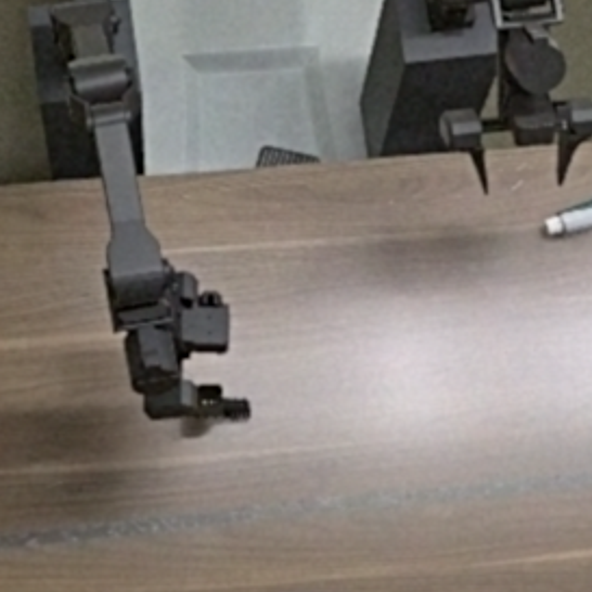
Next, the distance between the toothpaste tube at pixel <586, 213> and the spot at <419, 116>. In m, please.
0.38

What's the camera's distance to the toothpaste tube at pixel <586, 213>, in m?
2.74

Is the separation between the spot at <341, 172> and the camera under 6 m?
Yes.

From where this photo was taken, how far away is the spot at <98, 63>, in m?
2.42

